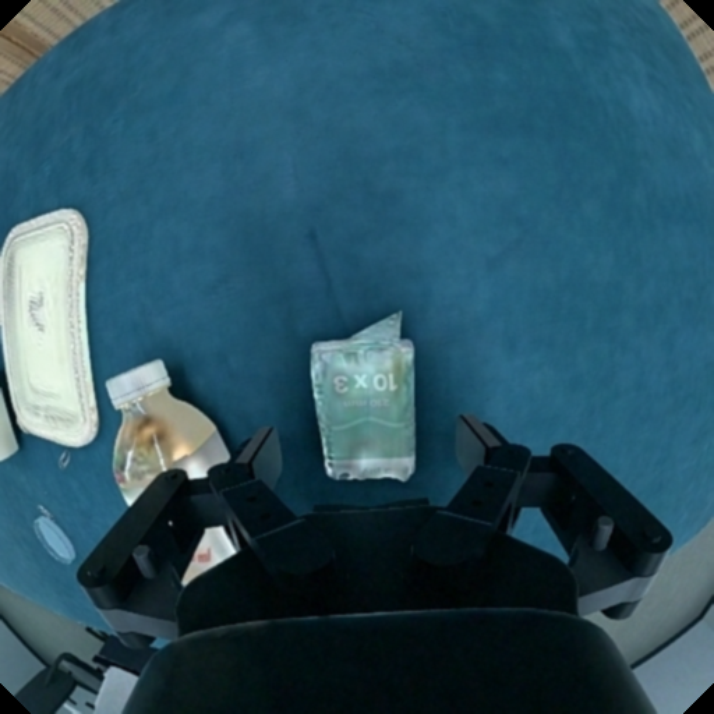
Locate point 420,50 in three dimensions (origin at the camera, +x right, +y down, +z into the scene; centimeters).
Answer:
(4.0, -19.4, 14.5)

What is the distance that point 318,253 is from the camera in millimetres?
171

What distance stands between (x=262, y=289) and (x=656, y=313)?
27.3 centimetres

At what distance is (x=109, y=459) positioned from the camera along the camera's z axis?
19.7 centimetres

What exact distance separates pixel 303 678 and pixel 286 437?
0.180 metres

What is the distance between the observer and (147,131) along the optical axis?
154 millimetres

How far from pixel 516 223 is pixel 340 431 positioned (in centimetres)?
15.3

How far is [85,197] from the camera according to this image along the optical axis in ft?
0.528

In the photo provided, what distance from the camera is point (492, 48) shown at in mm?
142

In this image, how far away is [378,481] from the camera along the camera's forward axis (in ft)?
0.644

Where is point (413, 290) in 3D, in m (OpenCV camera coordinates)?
(0.030, -0.036, 0.175)

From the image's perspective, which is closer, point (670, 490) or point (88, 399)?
point (88, 399)

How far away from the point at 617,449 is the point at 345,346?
0.727 feet

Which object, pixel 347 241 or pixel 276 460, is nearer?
pixel 276 460

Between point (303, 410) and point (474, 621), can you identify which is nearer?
point (474, 621)

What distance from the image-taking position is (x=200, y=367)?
0.183 m

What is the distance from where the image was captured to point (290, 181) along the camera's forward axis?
0.537 feet
